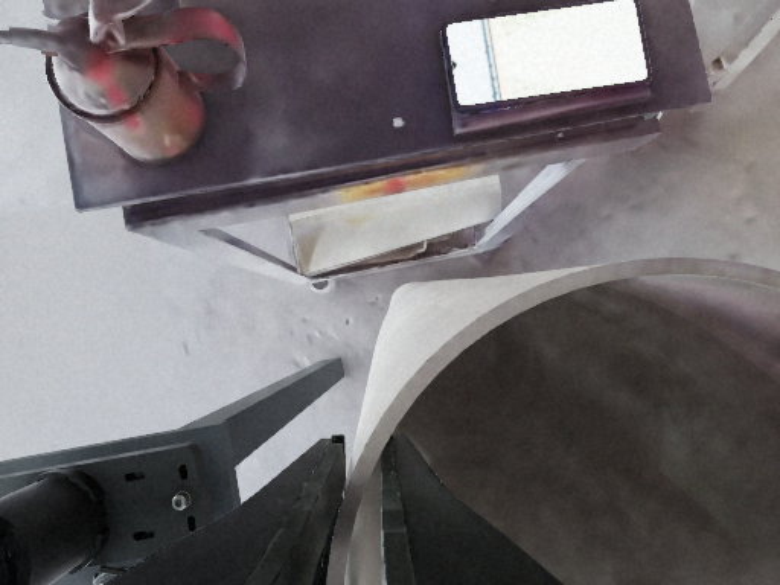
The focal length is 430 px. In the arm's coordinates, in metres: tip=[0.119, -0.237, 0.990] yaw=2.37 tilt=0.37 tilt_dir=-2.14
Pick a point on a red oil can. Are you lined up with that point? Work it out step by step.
Red oil can: pixel (99, 69)
Spot straight below the gripper: (418, 325)
Gap right in the picture ≈ -0.184 m
Gap up in the picture ≈ 0.181 m
Picture right, in the arm's axes = (cos(yaw), sin(yaw)) = (cos(2.37), sin(2.37)) = (-0.717, 0.697)
Picture up, in the arm's axes = (-sin(yaw), cos(yaw)) = (-0.697, -0.717)
Move = gap right × picture right + gap up × picture up = -0.184 × (-0.717, 0.697) + 0.181 × (-0.697, -0.717) = (0.006, -0.258) m
Goal = tip + move = (0.119, -0.237) + (0.006, -0.258) = (0.125, -0.495) m
Length of the move = √(0.006² + (-0.258)²) = 0.258 m
Lined up (within 0.02 m)? 0.258 ≥ 0.02, so no
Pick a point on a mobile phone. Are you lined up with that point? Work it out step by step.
Mobile phone: pixel (597, 75)
Spot straight below the gripper: (418, 325)
Gap right in the picture ≈ 0.154 m
Gap up in the picture ≈ 0.224 m
Picture right, in the arm's axes = (cos(yaw), sin(yaw)) = (cos(2.37), sin(2.37)) = (-0.717, 0.697)
Picture up, in the arm's axes = (-sin(yaw), cos(yaw)) = (-0.697, -0.717)
Move = gap right × picture right + gap up × picture up = 0.154 × (-0.717, 0.697) + 0.224 × (-0.697, -0.717) = (-0.267, -0.053) m
Goal = tip + move = (0.119, -0.237) + (-0.267, -0.053) = (-0.148, -0.290) m
Length of the move = √((-0.267)² + (-0.053)²) = 0.272 m
Lined up (within 0.02 m)? 0.272 ≥ 0.02, so no
